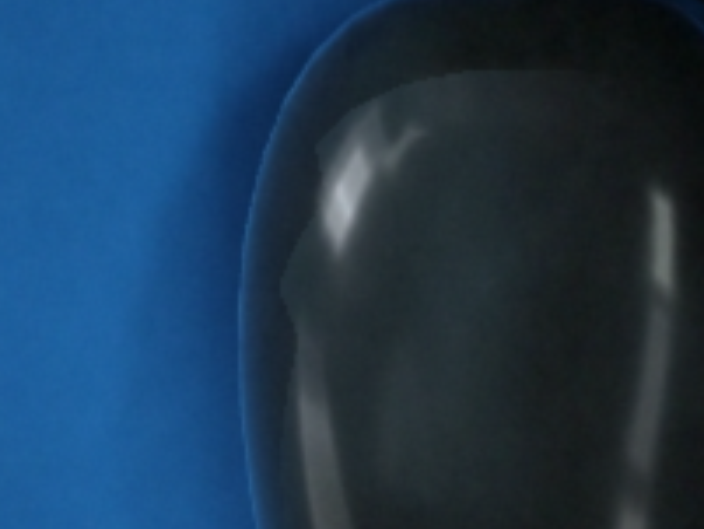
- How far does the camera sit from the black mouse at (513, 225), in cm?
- 9.3 centimetres.
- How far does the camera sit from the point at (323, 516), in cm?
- 10.5 centimetres.
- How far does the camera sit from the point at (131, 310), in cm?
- 13.5 centimetres.
